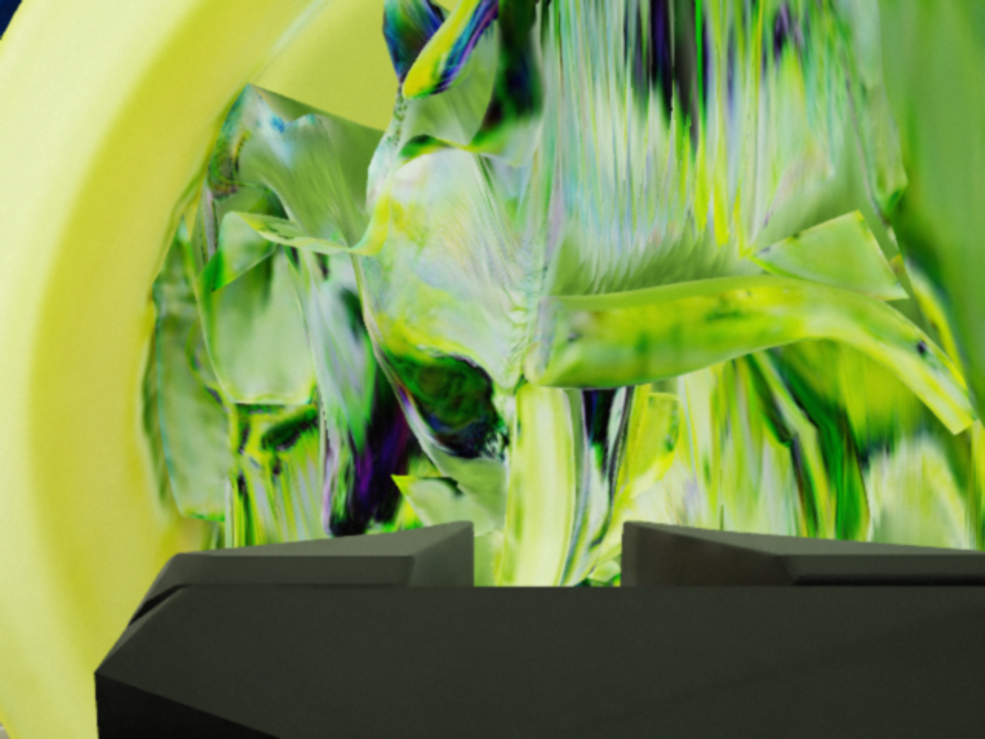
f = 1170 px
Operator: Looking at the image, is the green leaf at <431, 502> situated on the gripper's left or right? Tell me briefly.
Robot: I'd say left.
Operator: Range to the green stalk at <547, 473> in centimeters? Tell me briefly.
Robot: The camera is 17.4 centimeters from the green stalk at <547, 473>.
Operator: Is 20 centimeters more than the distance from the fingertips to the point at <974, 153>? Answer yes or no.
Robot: yes
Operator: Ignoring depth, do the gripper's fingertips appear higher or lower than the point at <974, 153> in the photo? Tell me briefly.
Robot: The gripper's fingertips are lower in the photo.
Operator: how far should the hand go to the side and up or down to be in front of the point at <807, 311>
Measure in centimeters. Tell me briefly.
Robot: Correction is 4.0 centimeters to the right and 3.0 centimeters up.
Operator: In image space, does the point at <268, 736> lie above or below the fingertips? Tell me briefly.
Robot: The point at <268, 736> appears below the fingertips in the frame.
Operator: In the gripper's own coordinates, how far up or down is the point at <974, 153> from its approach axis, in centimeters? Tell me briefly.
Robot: Go 5.3 centimeters up.
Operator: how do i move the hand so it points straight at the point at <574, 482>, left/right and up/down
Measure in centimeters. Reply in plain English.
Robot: 0.5 centimeters to the right and 0.6 centimeters up in the gripper's frame.
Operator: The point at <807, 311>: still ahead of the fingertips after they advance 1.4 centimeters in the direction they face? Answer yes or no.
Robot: yes
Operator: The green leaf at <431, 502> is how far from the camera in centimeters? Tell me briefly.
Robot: The depth is 18.7 centimeters.
